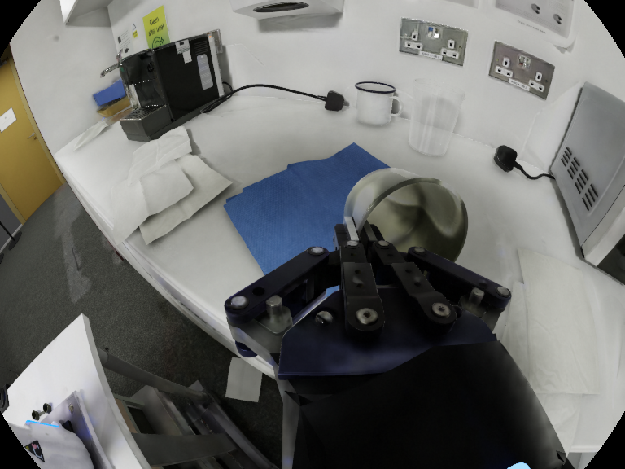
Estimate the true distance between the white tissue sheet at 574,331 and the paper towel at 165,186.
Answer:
About 64.6 cm.
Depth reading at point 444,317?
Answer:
Maybe 6.7 cm.
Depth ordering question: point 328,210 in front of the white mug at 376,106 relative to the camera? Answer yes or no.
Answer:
yes
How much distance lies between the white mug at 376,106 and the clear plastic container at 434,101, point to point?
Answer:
It's about 15.6 cm.
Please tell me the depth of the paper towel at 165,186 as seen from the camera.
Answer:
The paper towel at 165,186 sits about 37.0 cm away.
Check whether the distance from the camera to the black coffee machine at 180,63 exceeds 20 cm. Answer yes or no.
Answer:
yes
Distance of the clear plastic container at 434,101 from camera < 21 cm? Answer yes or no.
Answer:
no
